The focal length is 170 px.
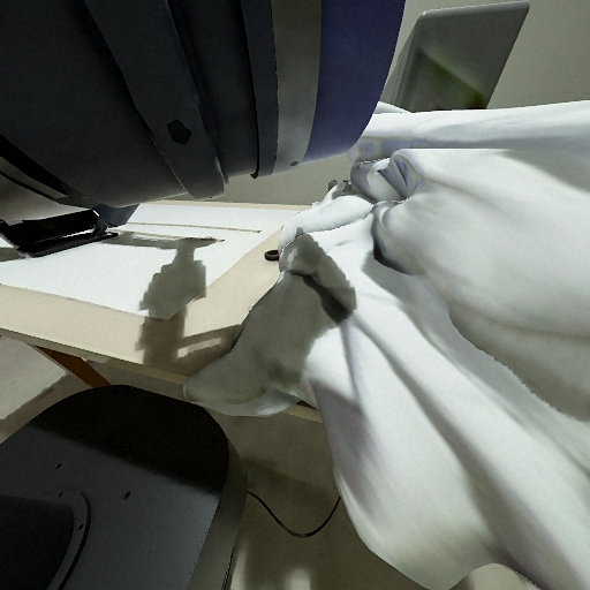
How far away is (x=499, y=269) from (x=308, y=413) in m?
0.136

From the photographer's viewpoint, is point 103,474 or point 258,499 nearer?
point 103,474

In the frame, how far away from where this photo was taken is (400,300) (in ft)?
0.301

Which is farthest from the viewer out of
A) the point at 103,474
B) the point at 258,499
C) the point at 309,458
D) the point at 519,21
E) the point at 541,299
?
the point at 309,458

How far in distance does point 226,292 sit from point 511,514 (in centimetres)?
26.9

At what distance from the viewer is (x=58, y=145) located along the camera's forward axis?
4.4 cm

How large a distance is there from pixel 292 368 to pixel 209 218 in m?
0.675

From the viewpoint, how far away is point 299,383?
10.7 cm

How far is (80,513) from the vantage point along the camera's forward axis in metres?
0.330

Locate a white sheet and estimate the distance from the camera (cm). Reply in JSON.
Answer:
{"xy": [180, 265], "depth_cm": 30.9}

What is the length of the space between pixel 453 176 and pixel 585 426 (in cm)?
11.1

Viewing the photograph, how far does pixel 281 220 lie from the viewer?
23.33 inches

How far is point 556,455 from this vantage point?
6.9 cm

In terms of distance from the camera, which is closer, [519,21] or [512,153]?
[512,153]

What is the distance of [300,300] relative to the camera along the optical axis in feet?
0.390

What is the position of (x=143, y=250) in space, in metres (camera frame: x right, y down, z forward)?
(-0.323, -0.094, 0.368)

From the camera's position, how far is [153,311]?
20.7 centimetres

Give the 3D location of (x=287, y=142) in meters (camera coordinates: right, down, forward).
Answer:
(-0.003, -0.058, 0.066)
